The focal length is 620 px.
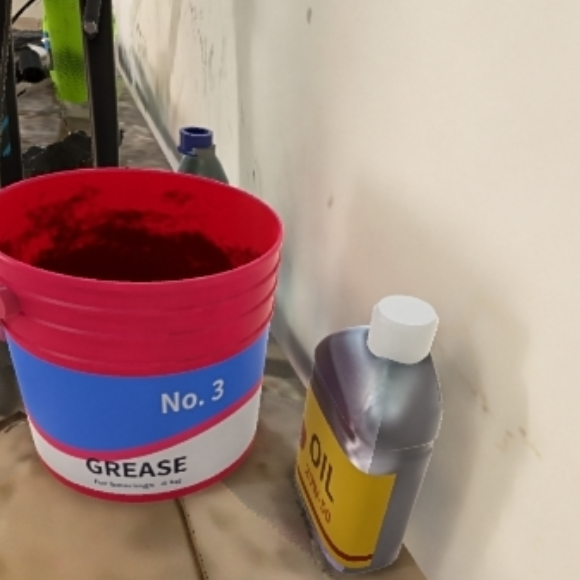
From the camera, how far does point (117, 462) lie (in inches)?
17.42

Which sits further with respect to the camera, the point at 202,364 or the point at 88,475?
the point at 88,475

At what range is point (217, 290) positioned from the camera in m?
0.395

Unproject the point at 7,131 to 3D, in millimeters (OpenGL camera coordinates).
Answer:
(-323, 177, -788)

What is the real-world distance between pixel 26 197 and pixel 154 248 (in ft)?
0.365

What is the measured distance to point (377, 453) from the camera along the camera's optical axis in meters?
0.359

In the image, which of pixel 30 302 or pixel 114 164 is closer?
pixel 30 302

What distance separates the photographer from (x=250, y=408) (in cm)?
48.9

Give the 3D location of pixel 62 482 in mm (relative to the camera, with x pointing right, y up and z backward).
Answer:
(-172, -148, -476)

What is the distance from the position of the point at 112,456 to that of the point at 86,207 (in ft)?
0.685

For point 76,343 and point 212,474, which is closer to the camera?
point 76,343

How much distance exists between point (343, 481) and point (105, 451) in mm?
171

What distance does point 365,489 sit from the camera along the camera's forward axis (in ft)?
1.219

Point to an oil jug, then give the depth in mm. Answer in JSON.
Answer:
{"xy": [345, 470], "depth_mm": 382}

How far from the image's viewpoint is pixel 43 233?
0.513 meters

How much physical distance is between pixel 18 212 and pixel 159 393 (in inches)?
7.07

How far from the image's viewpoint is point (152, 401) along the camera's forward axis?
417 mm

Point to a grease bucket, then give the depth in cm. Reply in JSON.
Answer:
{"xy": [107, 259], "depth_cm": 56.1}

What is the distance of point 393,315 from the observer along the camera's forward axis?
35.0 cm
